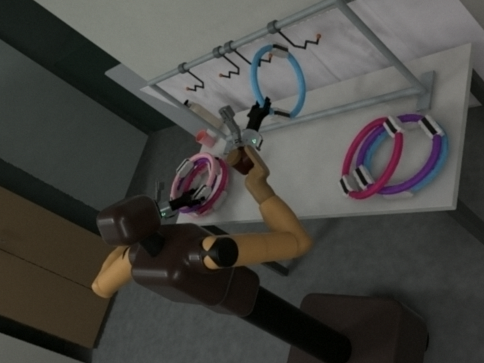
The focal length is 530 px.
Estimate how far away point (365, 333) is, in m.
2.016
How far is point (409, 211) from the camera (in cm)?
160.1
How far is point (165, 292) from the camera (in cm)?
163.5
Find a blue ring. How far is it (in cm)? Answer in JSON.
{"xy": [275, 48], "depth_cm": 193.1}
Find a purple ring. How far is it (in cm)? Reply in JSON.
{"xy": [435, 133], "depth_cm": 156.9}
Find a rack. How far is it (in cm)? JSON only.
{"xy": [423, 95], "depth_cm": 173.7}
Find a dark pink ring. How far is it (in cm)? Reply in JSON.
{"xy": [350, 191], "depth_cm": 172.0}
